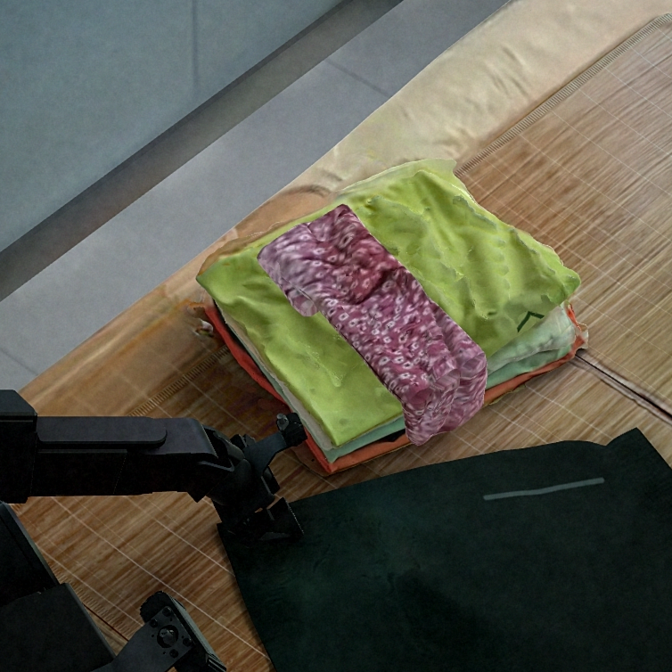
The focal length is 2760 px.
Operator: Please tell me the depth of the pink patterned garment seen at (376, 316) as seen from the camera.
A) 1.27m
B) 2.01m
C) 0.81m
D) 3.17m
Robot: D) 3.17m
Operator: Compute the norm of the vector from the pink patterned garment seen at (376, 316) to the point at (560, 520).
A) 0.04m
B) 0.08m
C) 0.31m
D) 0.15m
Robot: C) 0.31m
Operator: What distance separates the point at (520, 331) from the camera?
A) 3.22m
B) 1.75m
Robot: A) 3.22m
